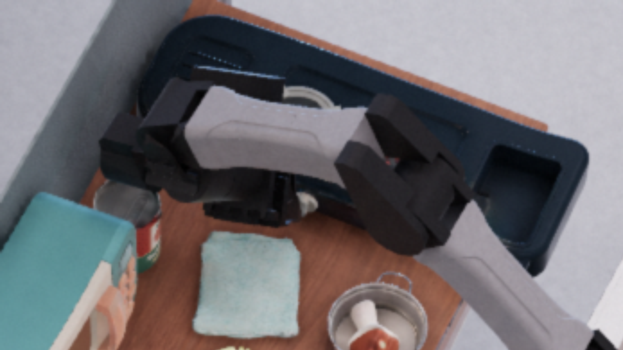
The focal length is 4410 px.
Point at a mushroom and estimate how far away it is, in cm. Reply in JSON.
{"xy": [372, 345], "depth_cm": 432.0}
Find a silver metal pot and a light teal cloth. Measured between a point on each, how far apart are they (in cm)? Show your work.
Silver metal pot: at (406, 307), depth ~ 438.2 cm
Light teal cloth: at (264, 295), depth ~ 438.0 cm
Difference across the image ~ 14.1 cm
Depth difference = 438.2 - 438.0 = 0.2 cm
Total distance = sqrt(difference across the image**2 + depth difference**2) = sqrt(14.1**2 + 0.2**2) = 14.1 cm
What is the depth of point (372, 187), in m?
4.042
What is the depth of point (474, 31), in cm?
546.7
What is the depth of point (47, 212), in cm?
424.1
